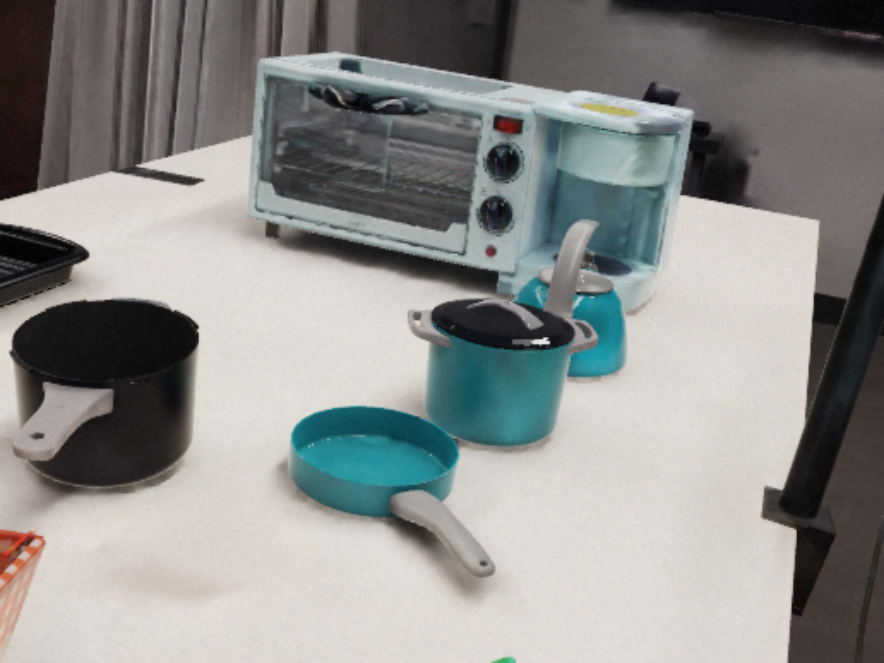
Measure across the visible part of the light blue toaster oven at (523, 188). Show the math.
True size ~ 46.7 cm
Opposite edges: (252, 146), (676, 213)
Apparent size = sqrt((676 - 252)**2 + (213 - 146)**2) = 429 px
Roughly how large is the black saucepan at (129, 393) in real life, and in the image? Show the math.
True size ~ 10.7 cm
Opposite edges: (15, 393), (195, 393)
Apparent size = 195 - 15 = 180 px
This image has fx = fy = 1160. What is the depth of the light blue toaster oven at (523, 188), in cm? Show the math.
Depth = focal length * true size / apparent size = 1160 * 46.7 / 429 = 126.3 cm
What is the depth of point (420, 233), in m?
1.226
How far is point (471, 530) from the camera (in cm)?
74.2
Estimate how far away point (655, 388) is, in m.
1.033
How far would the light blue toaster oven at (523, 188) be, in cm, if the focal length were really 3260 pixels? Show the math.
Depth = focal length * true size / apparent size = 3260 * 46.7 / 429 = 354.9 cm
